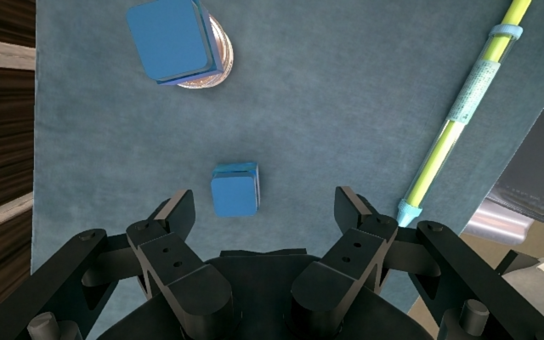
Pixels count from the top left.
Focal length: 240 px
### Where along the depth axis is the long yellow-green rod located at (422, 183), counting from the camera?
Estimated at 0.359 m.

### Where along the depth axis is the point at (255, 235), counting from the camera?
Estimated at 0.418 m.

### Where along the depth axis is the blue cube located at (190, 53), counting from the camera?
Estimated at 0.216 m.

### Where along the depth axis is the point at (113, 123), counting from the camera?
Estimated at 0.359 m.

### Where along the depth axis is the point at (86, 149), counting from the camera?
Estimated at 0.371 m.

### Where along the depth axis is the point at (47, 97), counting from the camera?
Estimated at 0.348 m.

